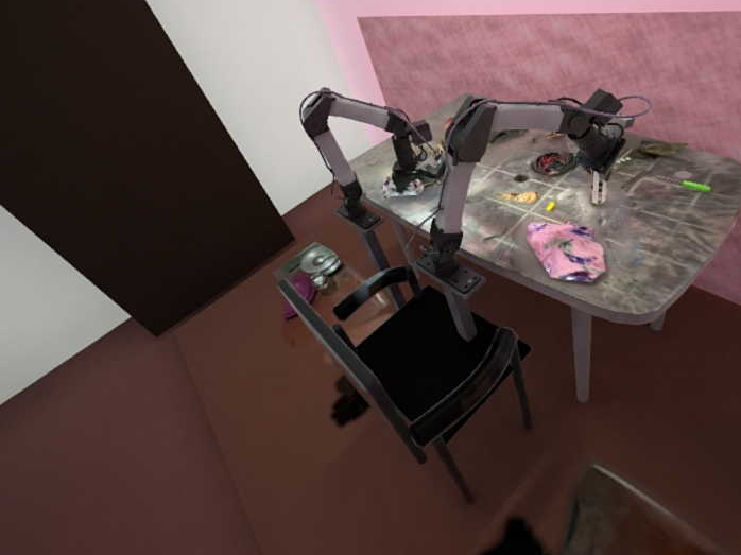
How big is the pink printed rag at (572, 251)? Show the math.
Physical span ~ 16.3 cm
Endpoints: (535, 253), (602, 250)
Apparent span = sqrt((602 - 535)**2 + (253 - 250)**2) = 67 px
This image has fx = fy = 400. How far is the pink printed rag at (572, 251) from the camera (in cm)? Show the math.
Distance = focal length * physical span / apparent span = 400 * 16.3 / 67 = 97.3 cm
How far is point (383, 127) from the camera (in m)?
1.228
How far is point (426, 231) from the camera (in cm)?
129.3
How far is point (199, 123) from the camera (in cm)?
213.4
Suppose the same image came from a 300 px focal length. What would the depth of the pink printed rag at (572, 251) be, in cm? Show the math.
Distance = focal length * physical span / apparent span = 300 * 16.3 / 67 = 73.0 cm
